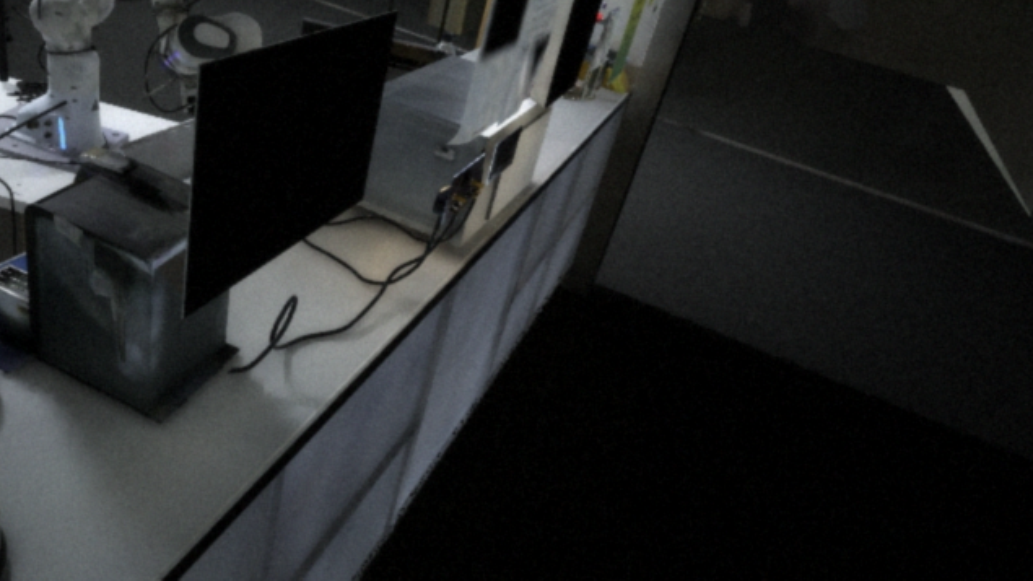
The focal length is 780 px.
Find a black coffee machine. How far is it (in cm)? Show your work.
Pixel: (147, 362)
Endpoints: (24, 225), (225, 331)
Size in pixels = sqrt((225 - 24)^2 + (331 - 225)^2) = 227 px
Actual size ≈ 30.1 cm
Distance = focal length * actual size / size in pixels = 780 * 30.1 / 227 = 103.4 cm
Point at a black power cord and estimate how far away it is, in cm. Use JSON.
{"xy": [309, 336], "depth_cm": 120.7}
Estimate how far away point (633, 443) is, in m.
2.520
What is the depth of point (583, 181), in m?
2.685
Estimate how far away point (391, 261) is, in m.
1.462
